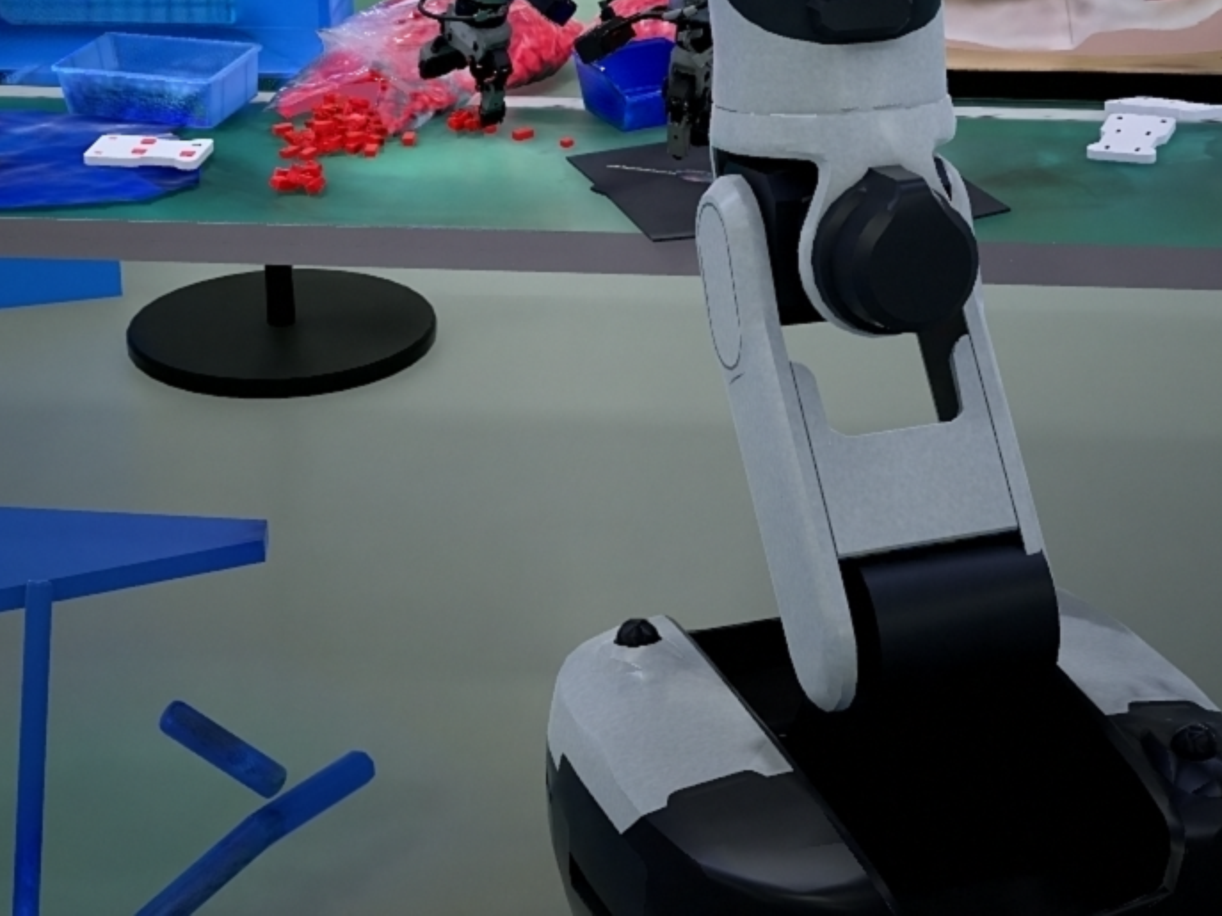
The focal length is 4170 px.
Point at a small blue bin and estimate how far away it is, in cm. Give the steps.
Position in the image: (201, 93)
Opposite edges: (56, 72), (257, 87)
Size in the image = sqrt((257 - 56)^2 + (87 - 72)^2) = 202 px
True size ≈ 22.0 cm
Distance from the camera = focal length * true size / size in the image = 4170 * 22.0 / 202 = 454.2 cm
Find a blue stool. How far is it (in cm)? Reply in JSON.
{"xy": [102, 559], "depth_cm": 417.9}
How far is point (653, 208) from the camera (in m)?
4.22
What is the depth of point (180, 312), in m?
5.95
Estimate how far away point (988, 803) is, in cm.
418.7
